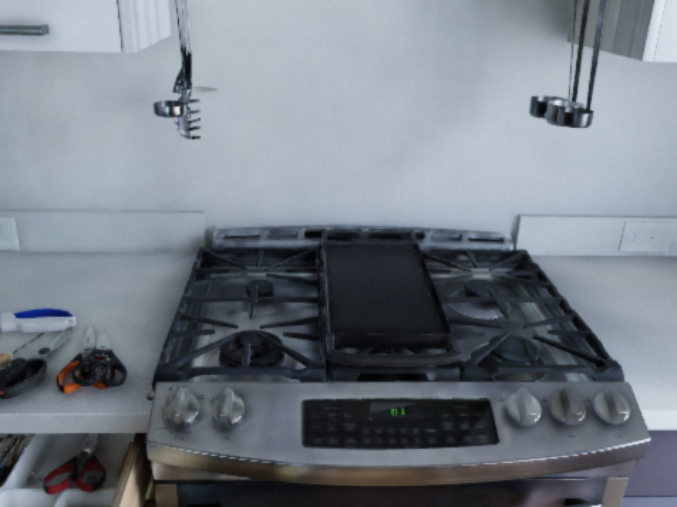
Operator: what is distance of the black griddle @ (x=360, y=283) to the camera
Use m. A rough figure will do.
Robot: 1.3 m
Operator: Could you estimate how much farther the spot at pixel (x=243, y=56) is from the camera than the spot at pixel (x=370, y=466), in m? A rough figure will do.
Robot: 0.5 m
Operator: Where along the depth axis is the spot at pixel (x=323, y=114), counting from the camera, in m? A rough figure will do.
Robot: 1.5 m
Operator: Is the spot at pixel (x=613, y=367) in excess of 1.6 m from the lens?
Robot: no
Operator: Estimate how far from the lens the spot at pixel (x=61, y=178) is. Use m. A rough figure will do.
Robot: 1.5 m
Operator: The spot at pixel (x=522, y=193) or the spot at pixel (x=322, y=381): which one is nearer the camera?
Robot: the spot at pixel (x=322, y=381)
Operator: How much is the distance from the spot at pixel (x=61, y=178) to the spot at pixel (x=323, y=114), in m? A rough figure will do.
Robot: 0.6 m
